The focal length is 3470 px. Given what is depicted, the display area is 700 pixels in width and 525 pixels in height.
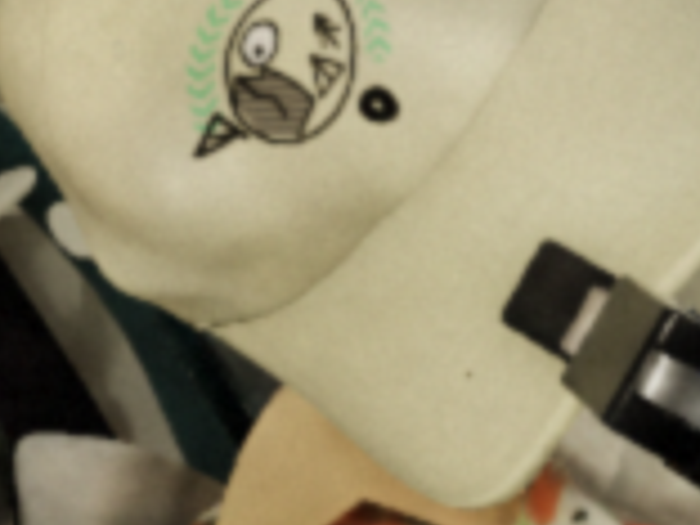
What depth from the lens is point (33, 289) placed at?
132.8cm

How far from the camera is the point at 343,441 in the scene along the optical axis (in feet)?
3.70

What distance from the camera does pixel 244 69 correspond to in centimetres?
82.2

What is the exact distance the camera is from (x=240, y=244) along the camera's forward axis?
83.9 centimetres

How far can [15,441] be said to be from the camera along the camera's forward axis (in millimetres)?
1283

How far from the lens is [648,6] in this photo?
0.82 meters

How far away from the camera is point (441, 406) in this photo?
31.91 inches
